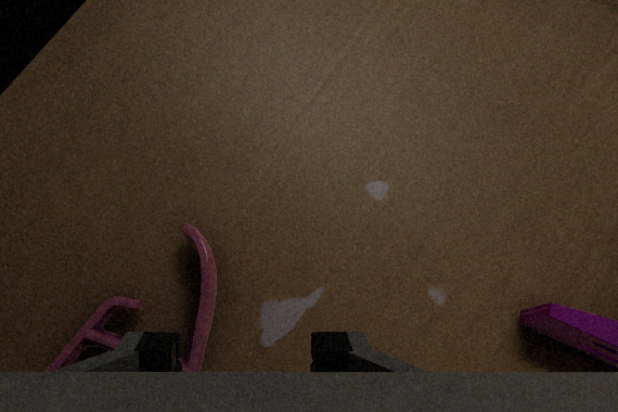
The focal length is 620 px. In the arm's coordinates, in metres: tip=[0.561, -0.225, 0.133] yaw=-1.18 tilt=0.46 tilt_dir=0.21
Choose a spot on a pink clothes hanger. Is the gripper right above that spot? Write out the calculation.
Pink clothes hanger: at (191, 355)
Spot straight below the gripper: (233, 369)
Gap right in the image ≈ -0.018 m
Gap up in the image ≈ 0.005 m
Image right, in the arm's axes = (cos(yaw), sin(yaw)) = (cos(-1.18), sin(-1.18)) = (0.381, -0.925)
Image up, in the arm's axes = (-sin(yaw), cos(yaw)) = (0.925, 0.381)
Move = gap right × image right + gap up × image up = -0.018 × (0.381, -0.925) + 0.005 × (0.925, 0.381) = (-0.002, 0.019) m
Goal = tip + move = (0.561, -0.225) + (-0.002, 0.019) = (0.559, -0.206) m
Distance to move = √((-0.002)² + 0.019²) = 0.019 m
Lined up (within 0.02 m)? 0.019 < 0.02, so yes
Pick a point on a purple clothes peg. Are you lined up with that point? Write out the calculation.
Purple clothes peg: at (559, 325)
Spot straight below the gripper: (233, 369)
Gap right in the image ≈ 0.144 m
Gap up in the image ≈ 0.019 m
Image right, in the arm's axes = (cos(yaw), sin(yaw)) = (cos(-1.18), sin(-1.18)) = (0.381, -0.925)
Image up, in the arm's axes = (-sin(yaw), cos(yaw)) = (0.925, 0.381)
Move = gap right × image right + gap up × image up = 0.144 × (0.381, -0.925) + 0.019 × (0.925, 0.381) = (0.072, -0.126) m
Goal = tip + move = (0.561, -0.225) + (0.072, -0.126) = (0.633, -0.351) m
Distance to move = √(0.072² + (-0.126)²) = 0.145 m
Lined up (within 0.02 m)? 0.145 ≥ 0.02, so no
